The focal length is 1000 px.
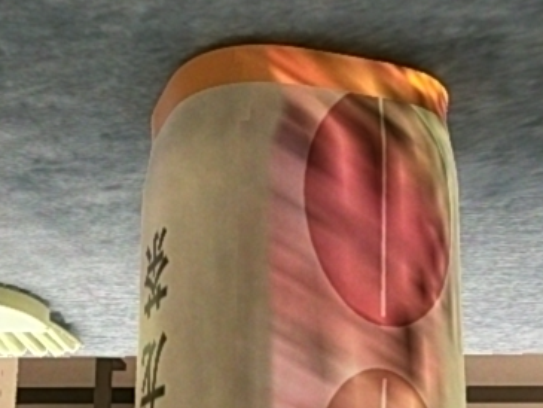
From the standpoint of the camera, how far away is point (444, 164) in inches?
8.14

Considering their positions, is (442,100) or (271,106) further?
(442,100)

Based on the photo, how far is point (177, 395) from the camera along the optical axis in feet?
0.60

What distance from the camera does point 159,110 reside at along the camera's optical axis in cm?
22.5

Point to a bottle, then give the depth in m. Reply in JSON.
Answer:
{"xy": [278, 262], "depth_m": 0.185}

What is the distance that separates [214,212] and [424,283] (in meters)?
0.04

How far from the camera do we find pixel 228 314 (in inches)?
7.17

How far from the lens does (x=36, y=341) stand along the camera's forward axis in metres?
0.45

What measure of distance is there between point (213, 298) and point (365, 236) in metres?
0.03

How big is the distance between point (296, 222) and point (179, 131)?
0.03m

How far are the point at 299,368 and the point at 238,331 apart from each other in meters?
0.01

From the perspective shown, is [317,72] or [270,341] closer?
[270,341]

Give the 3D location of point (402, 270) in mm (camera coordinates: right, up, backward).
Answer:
(25, -13, -192)

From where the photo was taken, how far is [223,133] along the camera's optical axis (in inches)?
7.66

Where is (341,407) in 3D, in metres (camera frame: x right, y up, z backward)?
(0.013, -0.037, -0.179)

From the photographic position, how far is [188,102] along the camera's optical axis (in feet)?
0.67

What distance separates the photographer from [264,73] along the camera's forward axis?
0.654 feet
